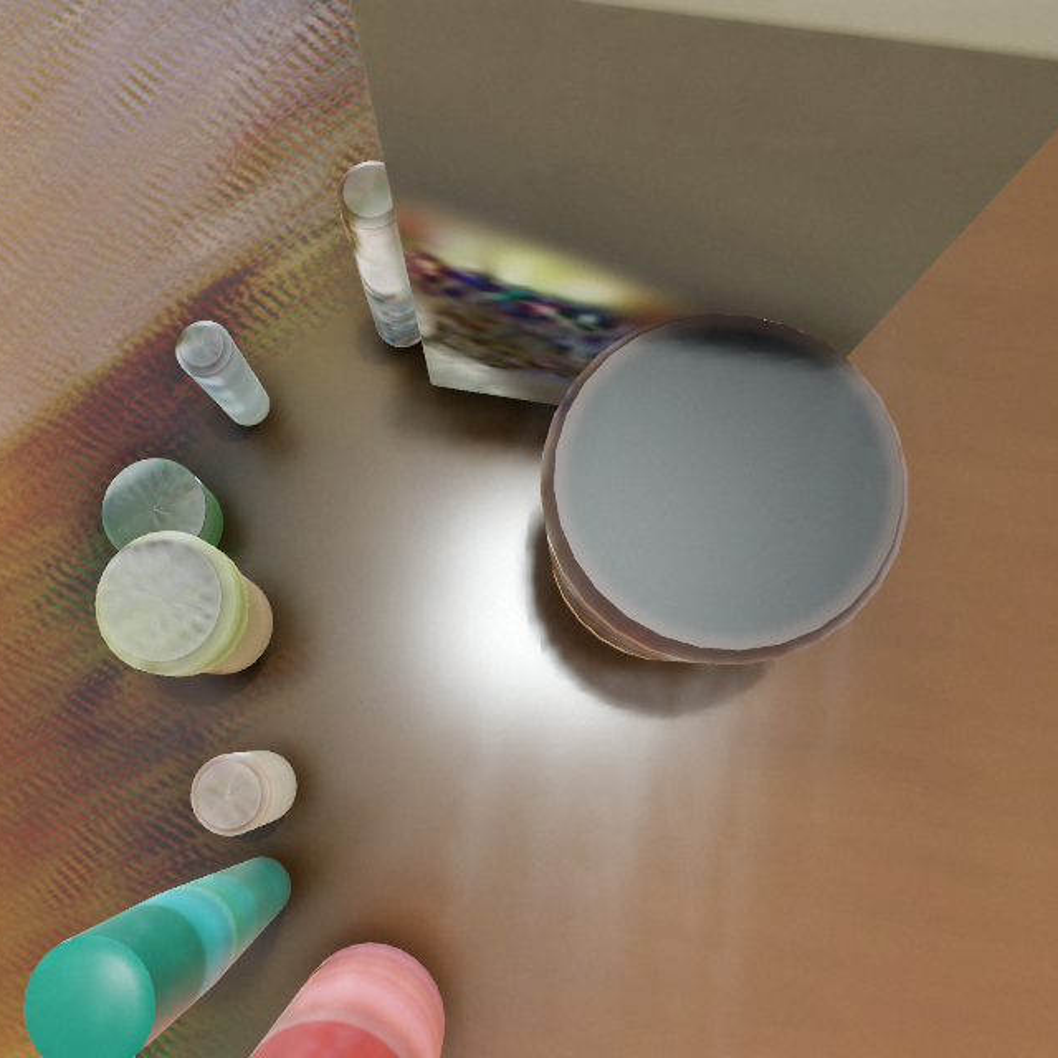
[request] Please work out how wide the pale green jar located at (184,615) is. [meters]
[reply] 0.038 m
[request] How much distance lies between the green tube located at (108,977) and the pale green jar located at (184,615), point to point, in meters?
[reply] 0.112 m
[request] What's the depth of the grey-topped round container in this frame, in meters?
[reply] 0.260 m
